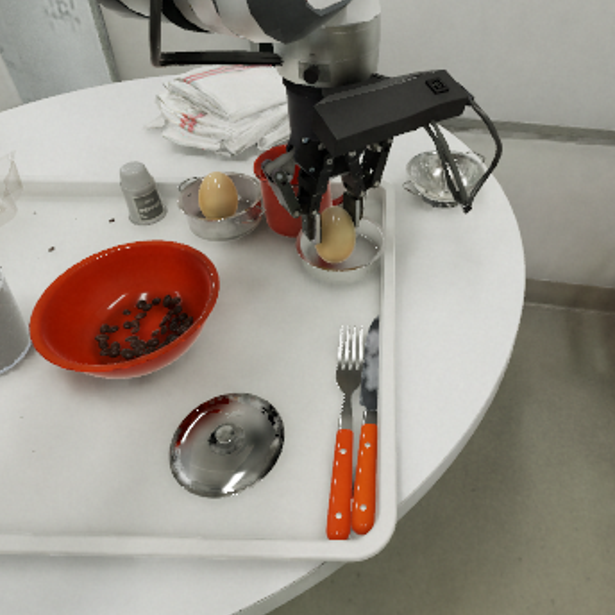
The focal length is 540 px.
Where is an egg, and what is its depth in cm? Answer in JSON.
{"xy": [335, 242], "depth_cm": 56.3}
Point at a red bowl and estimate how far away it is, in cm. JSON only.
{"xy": [59, 326], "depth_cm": 50.3}
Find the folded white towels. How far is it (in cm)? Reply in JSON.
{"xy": [177, 118], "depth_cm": 78.4}
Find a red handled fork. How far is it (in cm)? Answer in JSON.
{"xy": [336, 503], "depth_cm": 40.2}
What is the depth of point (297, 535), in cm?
39.6
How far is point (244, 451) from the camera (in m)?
0.438
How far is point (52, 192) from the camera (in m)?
0.702
